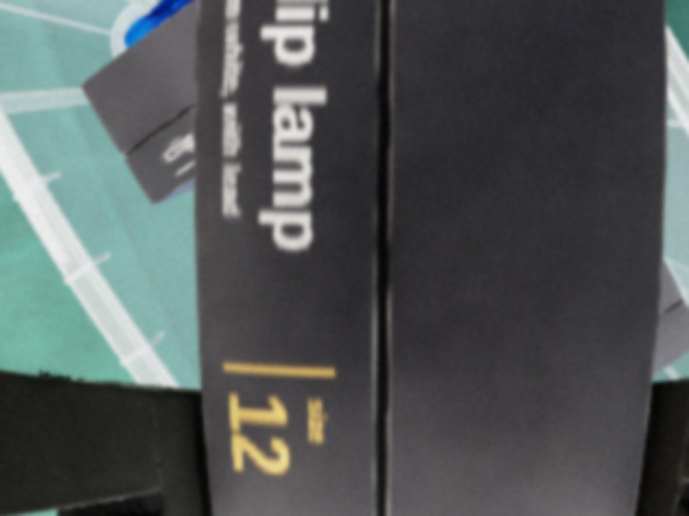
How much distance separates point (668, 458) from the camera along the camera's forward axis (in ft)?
0.234

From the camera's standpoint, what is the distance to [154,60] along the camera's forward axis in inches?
8.87

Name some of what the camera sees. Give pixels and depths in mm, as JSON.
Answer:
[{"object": "black box", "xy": [486, 160], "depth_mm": 69}]

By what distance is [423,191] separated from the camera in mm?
71

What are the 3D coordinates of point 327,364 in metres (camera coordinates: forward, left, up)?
(0.075, 0.002, -0.012)

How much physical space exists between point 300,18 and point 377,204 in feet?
0.070

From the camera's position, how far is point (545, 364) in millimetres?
73

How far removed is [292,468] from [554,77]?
53 mm

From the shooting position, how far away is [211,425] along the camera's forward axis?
0.257ft

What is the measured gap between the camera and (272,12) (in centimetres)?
6.9

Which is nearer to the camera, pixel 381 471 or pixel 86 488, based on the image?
pixel 86 488

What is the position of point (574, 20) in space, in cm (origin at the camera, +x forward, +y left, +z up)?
(6.6, -2.4, 2.4)

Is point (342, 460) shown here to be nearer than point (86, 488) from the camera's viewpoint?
No

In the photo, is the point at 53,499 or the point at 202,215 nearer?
the point at 53,499

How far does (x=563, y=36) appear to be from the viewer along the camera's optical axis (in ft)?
0.217

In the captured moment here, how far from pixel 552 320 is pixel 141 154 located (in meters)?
0.192

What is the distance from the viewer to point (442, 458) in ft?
0.250
